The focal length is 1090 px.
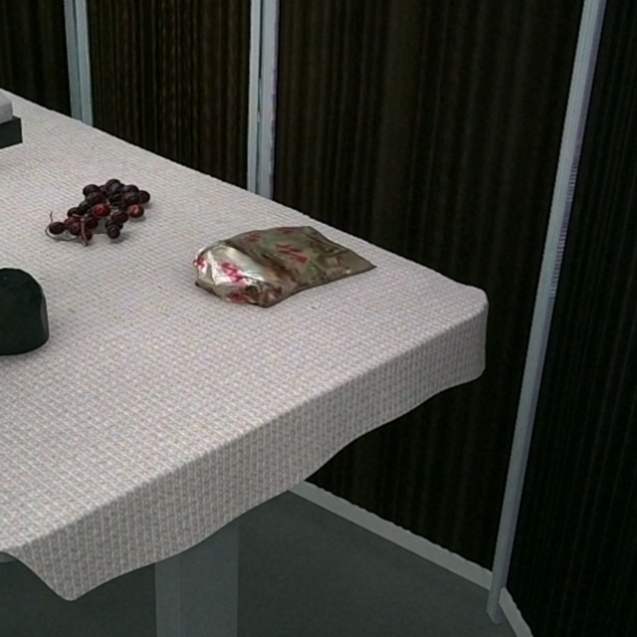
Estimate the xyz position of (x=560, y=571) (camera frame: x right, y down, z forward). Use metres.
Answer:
(0.330, 0.345, 1.479)

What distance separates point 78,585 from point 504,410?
2.798 feet

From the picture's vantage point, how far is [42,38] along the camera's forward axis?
6.603 feet

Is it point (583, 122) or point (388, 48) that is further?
point (388, 48)

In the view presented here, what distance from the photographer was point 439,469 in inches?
66.53

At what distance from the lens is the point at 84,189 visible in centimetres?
134.4

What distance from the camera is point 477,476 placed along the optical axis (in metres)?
1.648

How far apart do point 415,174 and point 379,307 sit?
40.3 centimetres

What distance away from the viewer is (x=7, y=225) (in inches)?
51.39

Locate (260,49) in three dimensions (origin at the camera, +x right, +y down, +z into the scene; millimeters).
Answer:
(-86, -395, 1596)

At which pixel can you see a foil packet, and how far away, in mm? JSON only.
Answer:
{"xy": [265, 261], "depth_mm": 1186}

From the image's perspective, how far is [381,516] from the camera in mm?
1803

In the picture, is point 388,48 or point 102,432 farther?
point 388,48

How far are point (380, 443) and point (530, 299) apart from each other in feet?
1.311

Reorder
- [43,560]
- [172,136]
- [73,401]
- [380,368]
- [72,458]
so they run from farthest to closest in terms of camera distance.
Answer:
1. [172,136]
2. [380,368]
3. [73,401]
4. [72,458]
5. [43,560]

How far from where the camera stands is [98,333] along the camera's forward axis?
1.085m

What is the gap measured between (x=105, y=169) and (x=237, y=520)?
56.3 cm

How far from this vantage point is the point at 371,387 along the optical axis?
3.491 ft
